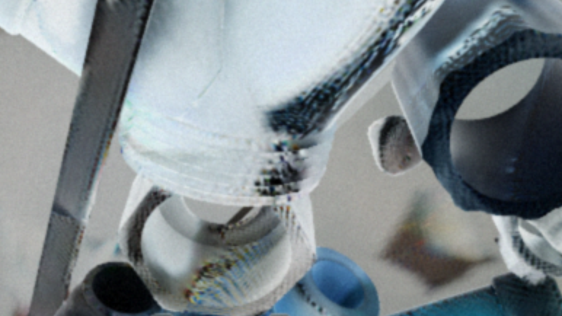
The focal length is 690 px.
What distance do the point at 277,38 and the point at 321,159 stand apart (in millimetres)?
32

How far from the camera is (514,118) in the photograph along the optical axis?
0.585 feet

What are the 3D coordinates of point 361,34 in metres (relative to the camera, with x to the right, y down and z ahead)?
(0.015, -0.023, 0.126)

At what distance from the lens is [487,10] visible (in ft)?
0.477

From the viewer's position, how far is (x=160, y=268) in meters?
0.180

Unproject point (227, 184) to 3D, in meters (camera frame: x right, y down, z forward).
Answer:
(-0.011, 0.005, 0.136)

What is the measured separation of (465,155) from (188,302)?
0.079 metres

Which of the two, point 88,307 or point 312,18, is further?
point 88,307

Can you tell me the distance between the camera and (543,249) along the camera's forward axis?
196 mm

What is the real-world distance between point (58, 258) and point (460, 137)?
0.359 feet

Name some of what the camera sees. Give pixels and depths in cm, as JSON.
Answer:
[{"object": "white hexagonal nut", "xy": [223, 275], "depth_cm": 19.1}]

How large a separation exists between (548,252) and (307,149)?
91 mm

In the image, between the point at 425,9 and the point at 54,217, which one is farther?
the point at 54,217

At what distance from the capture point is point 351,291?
20.0 cm

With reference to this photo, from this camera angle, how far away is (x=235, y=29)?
0.421ft

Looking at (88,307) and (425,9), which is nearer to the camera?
(425,9)

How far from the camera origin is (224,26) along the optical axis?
0.424 feet

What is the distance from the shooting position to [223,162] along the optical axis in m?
0.136
